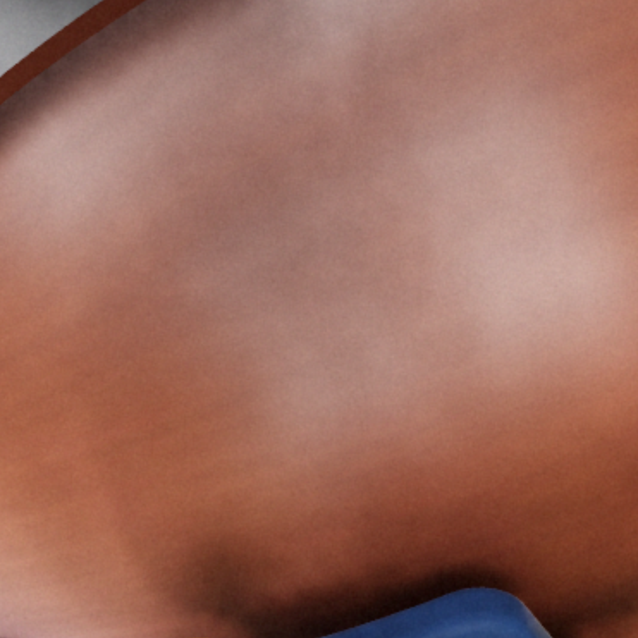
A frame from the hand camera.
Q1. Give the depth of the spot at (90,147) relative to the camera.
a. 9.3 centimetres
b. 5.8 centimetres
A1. a

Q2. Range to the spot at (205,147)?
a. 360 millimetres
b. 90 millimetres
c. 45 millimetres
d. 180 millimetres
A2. b

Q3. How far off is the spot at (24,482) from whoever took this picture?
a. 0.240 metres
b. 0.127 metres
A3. b

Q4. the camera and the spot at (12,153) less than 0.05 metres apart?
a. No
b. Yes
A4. a

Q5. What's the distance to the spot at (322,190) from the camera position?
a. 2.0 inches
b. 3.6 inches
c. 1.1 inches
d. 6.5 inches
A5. b

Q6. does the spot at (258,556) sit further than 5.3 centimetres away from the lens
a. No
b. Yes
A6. b

